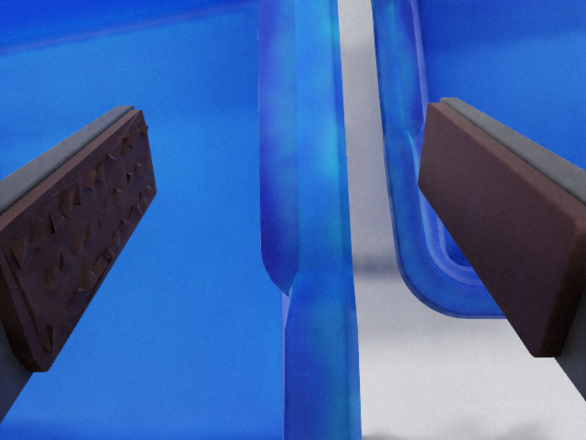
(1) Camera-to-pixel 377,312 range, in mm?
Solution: That's 257 millimeters.
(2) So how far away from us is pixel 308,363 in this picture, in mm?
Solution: It's 75 millimeters away.
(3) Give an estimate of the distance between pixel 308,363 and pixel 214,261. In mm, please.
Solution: The distance is about 98 millimeters.
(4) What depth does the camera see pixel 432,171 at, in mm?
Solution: Approximately 90 millimeters.
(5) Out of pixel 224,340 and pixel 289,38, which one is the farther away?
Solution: The farther one is pixel 224,340.
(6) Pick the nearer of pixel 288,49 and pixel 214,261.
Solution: Pixel 288,49 is nearer.
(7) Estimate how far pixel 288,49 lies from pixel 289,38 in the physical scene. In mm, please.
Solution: Roughly 3 millimeters.
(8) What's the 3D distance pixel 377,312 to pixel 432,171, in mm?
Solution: Roughly 179 millimeters in a straight line.
